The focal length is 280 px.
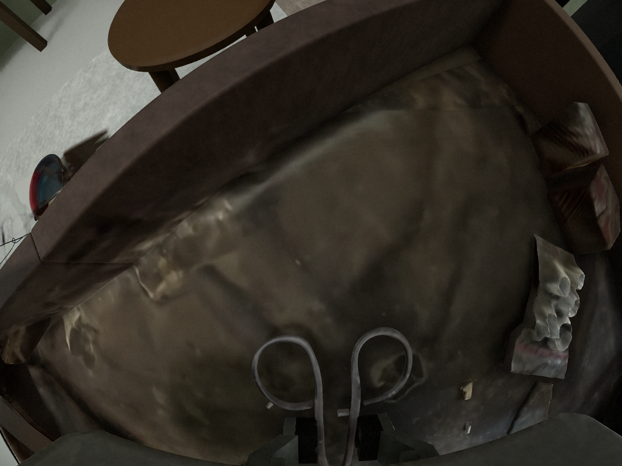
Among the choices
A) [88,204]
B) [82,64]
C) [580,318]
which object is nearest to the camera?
[88,204]

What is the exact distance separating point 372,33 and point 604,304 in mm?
255

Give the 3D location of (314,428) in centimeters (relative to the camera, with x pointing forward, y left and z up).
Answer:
(10.1, -0.1, -8.4)

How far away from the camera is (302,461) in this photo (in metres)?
0.095

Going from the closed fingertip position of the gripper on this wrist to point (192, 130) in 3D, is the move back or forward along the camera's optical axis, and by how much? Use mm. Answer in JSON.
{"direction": "back", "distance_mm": 24}

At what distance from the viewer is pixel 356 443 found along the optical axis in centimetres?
10.6

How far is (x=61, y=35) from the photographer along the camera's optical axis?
0.828 metres

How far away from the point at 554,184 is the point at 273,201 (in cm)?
18.7

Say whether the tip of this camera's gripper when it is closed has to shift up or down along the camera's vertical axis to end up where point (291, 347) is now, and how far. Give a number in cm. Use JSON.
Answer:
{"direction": "up", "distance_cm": 3.4}

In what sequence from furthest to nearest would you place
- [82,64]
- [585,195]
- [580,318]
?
[82,64]
[580,318]
[585,195]

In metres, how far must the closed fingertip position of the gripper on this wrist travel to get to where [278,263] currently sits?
0.088

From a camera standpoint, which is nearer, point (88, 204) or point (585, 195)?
point (88, 204)

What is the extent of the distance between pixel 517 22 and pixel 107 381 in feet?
1.198

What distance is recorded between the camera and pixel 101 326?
14.7 centimetres

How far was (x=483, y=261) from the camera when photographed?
0.140m

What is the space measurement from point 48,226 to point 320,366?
14.4cm

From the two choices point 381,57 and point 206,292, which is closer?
point 381,57

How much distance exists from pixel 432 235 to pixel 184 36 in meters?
0.420

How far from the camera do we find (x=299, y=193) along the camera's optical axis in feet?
0.488

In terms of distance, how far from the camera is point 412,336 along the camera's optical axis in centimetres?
13.8

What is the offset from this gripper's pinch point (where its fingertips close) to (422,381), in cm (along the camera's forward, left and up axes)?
(2.1, -5.1, 1.0)

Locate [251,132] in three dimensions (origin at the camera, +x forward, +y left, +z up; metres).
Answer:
(0.118, 0.026, 0.045)

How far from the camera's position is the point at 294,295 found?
0.140 metres

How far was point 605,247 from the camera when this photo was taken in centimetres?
10.5

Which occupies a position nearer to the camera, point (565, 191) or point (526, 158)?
point (565, 191)

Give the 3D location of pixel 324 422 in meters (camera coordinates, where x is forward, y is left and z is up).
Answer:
(0.134, -0.007, -0.107)

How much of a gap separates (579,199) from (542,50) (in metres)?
0.099
